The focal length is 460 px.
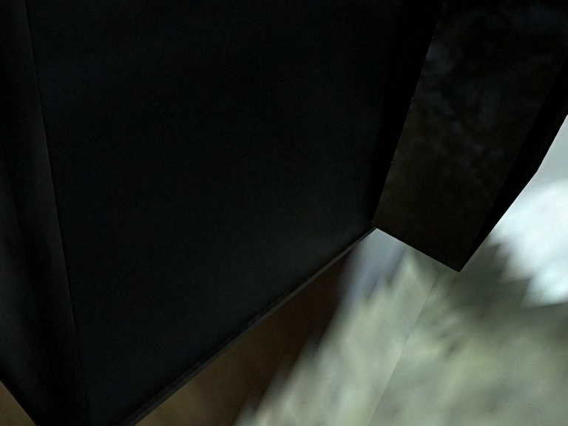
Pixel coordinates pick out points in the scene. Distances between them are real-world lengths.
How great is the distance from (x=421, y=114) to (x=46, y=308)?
2455 millimetres

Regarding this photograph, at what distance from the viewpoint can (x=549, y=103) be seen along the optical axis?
2.795m

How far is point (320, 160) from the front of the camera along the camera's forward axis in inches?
92.03

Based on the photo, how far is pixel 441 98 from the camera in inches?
112.44

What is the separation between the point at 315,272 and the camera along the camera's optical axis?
2996 millimetres

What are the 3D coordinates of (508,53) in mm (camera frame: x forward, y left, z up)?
(2535, -1246, 885)

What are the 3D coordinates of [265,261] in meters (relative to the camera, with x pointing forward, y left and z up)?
(2.370, 0.098, -0.251)

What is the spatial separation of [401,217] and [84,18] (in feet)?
8.852

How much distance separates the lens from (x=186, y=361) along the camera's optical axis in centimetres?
219.8

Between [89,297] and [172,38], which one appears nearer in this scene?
[172,38]

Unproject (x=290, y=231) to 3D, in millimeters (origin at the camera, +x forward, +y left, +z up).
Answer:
(2444, -34, -101)

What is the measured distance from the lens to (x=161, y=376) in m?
2.074

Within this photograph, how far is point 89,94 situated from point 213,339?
1509 mm

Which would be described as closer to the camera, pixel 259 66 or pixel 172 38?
pixel 172 38

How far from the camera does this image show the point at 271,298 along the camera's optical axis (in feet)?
8.719

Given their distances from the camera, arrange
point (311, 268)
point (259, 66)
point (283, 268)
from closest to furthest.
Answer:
1. point (259, 66)
2. point (283, 268)
3. point (311, 268)

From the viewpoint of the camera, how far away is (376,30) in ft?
7.097

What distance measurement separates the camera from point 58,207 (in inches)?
48.16

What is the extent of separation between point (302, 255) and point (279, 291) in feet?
0.836

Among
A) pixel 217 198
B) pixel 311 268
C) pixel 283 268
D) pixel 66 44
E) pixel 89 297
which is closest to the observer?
pixel 66 44

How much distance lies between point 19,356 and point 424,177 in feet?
8.307

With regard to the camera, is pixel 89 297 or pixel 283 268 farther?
pixel 283 268

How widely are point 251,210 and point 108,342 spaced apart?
2.570 feet
